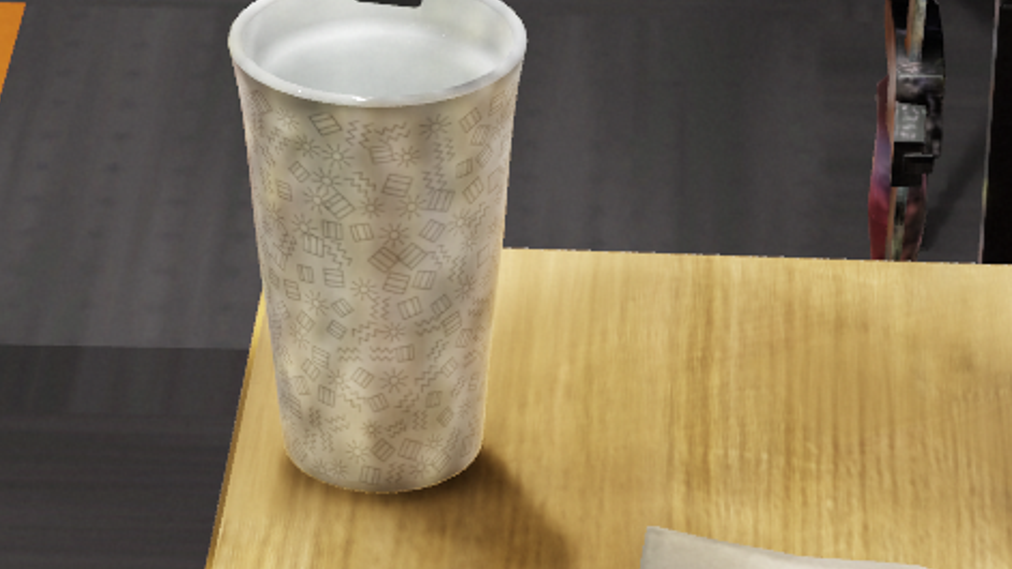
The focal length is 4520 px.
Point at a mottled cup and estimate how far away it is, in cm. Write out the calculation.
Location: (349, 226)
Edges: (255, 232), (502, 232)
Apparent span = 502 − 255 = 247 px
Real span ≈ 7.6 cm
Depth = focal length × real span / apparent span = 4520 × 7.6 / 247 = 139.1 cm
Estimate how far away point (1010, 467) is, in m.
1.457
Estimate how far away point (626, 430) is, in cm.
147.1
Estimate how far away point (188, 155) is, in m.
3.283
